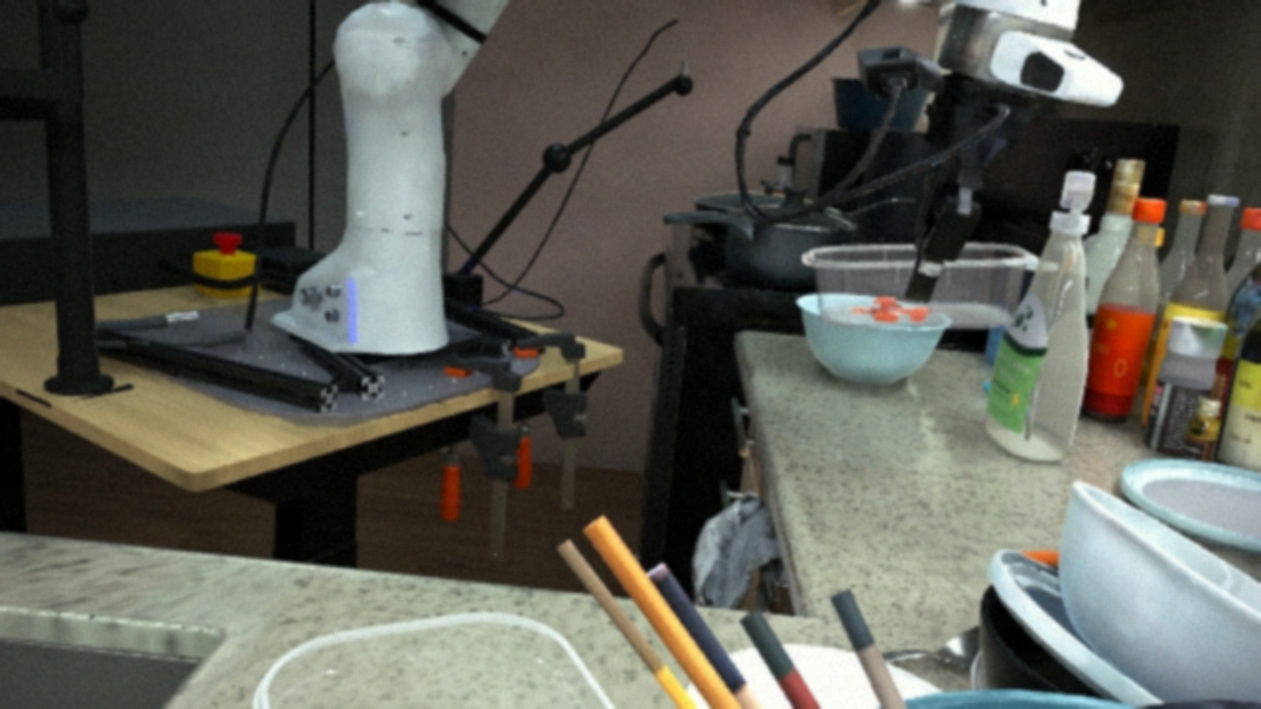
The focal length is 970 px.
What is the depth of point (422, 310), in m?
1.146
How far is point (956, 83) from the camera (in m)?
0.734
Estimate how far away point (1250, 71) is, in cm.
124.7
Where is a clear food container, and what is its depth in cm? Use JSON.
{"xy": [856, 288], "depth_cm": 82.7}
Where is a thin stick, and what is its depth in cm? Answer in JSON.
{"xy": [773, 658], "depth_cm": 30.9}
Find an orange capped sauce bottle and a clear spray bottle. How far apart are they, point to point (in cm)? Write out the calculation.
Orange capped sauce bottle: at (1124, 322), depth: about 105.3 cm
Clear spray bottle: at (1055, 357), depth: about 91.3 cm
Difference across the image: about 14.1 cm
Depth difference = 105.3 - 91.3 = 14.0 cm
Total distance = sqrt(difference across the image^2 + depth difference^2) = sqrt(14.1^2 + 14.0^2) = 19.9 cm
